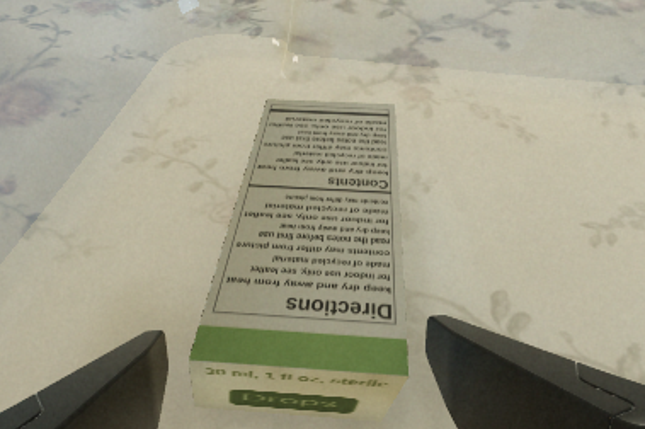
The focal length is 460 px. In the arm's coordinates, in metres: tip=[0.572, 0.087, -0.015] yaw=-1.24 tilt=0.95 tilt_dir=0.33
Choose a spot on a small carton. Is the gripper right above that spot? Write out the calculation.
Small carton: at (302, 237)
Spot straight below the gripper: (296, 353)
Offset right in the picture ≈ 0.002 m
Offset up in the picture ≈ 0.026 m
Picture right, in the arm's axes = (cos(yaw), sin(yaw)) = (cos(-1.24), sin(-1.24)) = (0.325, -0.946)
Picture up, in the arm's axes = (-sin(yaw), cos(yaw)) = (0.946, 0.325)
Move = offset right × picture right + offset up × picture up = 0.002 × (0.325, -0.946) + 0.026 × (0.946, 0.325) = (0.025, 0.007) m
New position = tip + move = (0.572, 0.087) + (0.025, 0.007) = (0.597, 0.094) m
Distance to move = √(0.025² + 0.007²) = 0.026 m
Lined up (within 0.02 m)? 0.026 ≥ 0.02, so no
